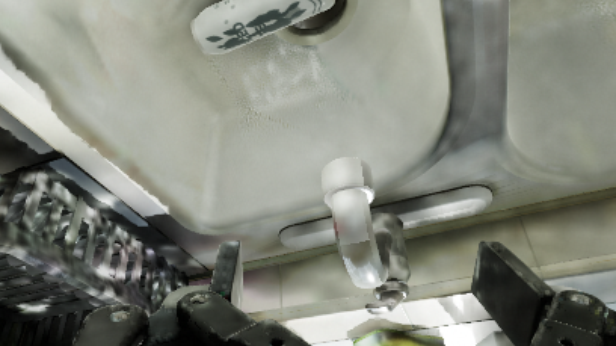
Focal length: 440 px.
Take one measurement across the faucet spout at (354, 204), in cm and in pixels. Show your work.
True size ≈ 8.1 cm
Edge pixels: (341, 158), (377, 286)
Apparent size = √((377 − 341)² + (286 − 158)²) = 133 px
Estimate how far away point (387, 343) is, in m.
0.591
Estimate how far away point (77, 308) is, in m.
0.687
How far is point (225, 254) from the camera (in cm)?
14.2
